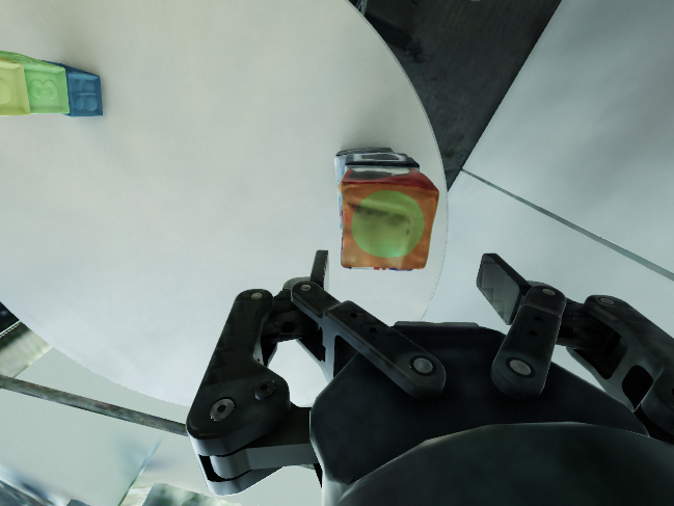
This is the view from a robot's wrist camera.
camera distance: the patterned plush cube at pixel (367, 161) less than the blue block at pixel (82, 100)? Answer: Yes.
Say how much deeper the point at (18, 286) sits than the green block at pixel (49, 97). Roughly is fine. Don't use digits. Answer: Twenty-three centimetres.
Is it more than 30 centimetres from the camera to the point at (394, 286)? Answer: Yes.
Which one is less deep in the scene, the point at (275, 127) or the point at (130, 301)? Answer: The point at (275, 127).
Judging from the image, how far is the patterned plush cube at pixel (367, 161) from the point at (394, 286)? Roughly is fine. Don't use digits. Answer: Thirty-one centimetres.
I'd like the distance from the camera to the point at (196, 426). Roughly is fine. Don't use digits. Answer: Six centimetres.
Can you tell me whether the point at (59, 272) or the point at (88, 98) is closer to the camera? Answer: The point at (88, 98).
